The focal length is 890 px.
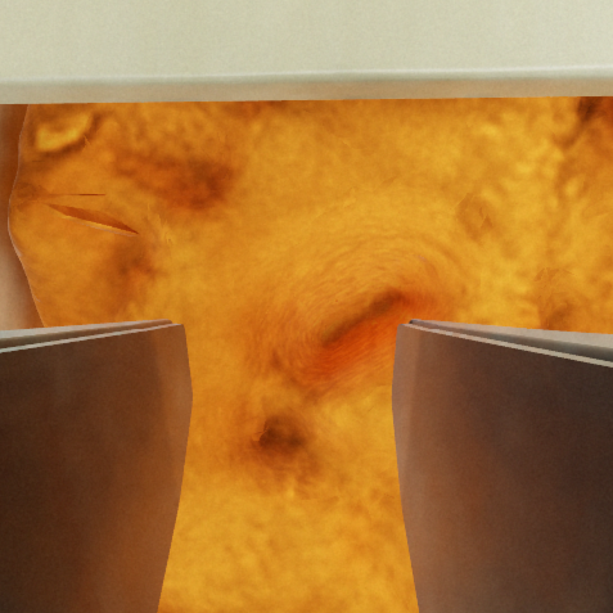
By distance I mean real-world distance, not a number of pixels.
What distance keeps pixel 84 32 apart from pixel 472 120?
54 mm

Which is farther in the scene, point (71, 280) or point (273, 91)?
point (71, 280)

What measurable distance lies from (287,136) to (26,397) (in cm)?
8.7

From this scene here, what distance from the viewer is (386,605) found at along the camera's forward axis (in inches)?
5.29

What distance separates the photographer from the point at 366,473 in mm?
142

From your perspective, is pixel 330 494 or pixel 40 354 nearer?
pixel 40 354

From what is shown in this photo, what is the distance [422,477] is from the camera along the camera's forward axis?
0.07 m

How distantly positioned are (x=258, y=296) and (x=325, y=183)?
0.068 ft

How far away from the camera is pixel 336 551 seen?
0.443 feet

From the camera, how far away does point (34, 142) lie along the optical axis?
0.13 meters

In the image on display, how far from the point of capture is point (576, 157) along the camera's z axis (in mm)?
127

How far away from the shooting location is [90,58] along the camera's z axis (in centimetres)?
9.8

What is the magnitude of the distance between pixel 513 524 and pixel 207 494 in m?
0.09

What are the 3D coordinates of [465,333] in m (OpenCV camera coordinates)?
(0.011, 0.002, 0.061)

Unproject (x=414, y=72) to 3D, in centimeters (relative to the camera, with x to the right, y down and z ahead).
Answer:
(1.2, -2.6, 9.6)

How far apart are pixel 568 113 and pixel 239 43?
0.173 ft

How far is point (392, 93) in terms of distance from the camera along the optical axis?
0.335 feet

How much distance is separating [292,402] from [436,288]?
0.03 metres

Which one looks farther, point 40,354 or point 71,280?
point 71,280

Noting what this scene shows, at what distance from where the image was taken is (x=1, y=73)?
0.10 m

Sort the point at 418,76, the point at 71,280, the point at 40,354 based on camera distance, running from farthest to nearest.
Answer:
the point at 71,280, the point at 418,76, the point at 40,354

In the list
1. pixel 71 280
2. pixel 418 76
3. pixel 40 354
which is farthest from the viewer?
pixel 71 280

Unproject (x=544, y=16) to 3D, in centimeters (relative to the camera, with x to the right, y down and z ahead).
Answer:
(2.6, -3.2, 9.6)
